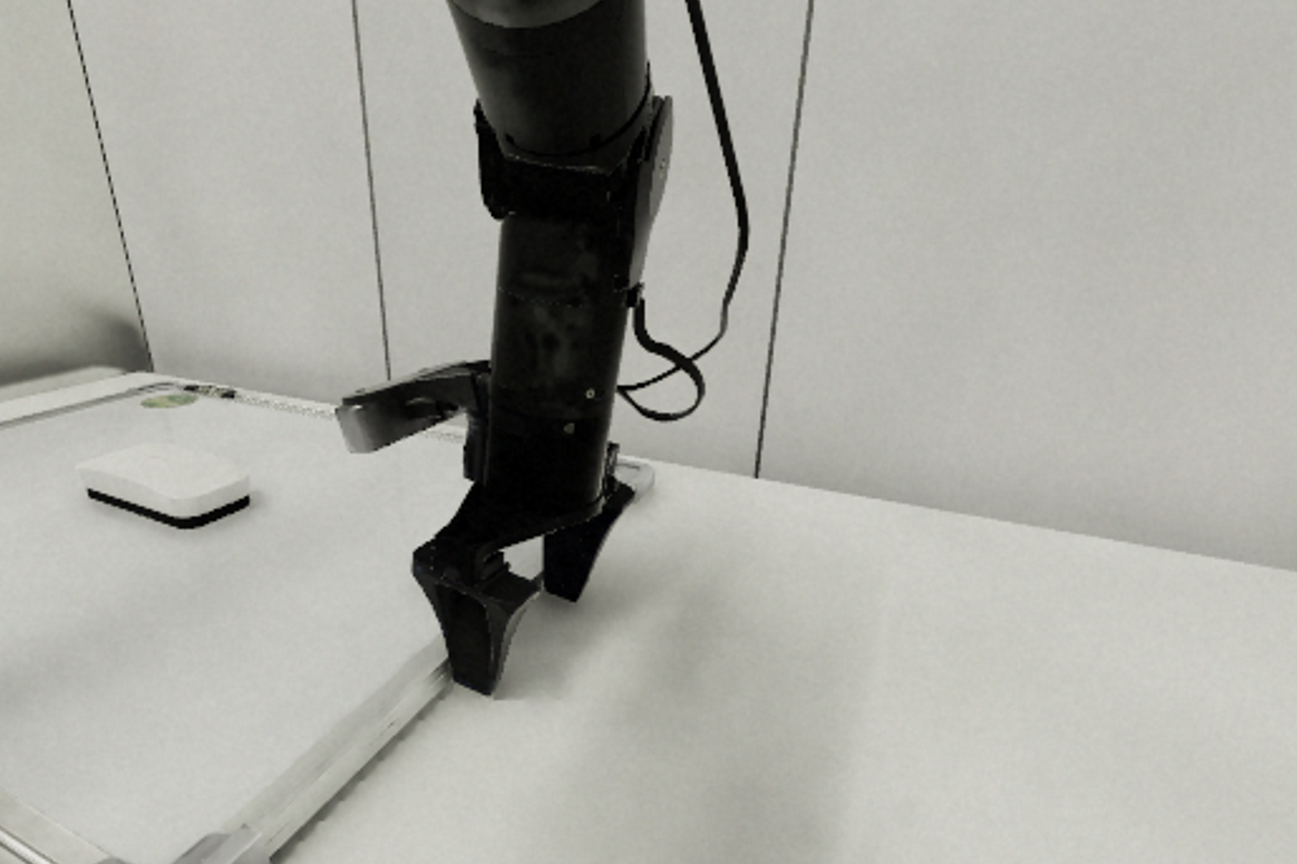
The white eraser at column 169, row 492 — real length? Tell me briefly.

It comes to about 12.6 cm.

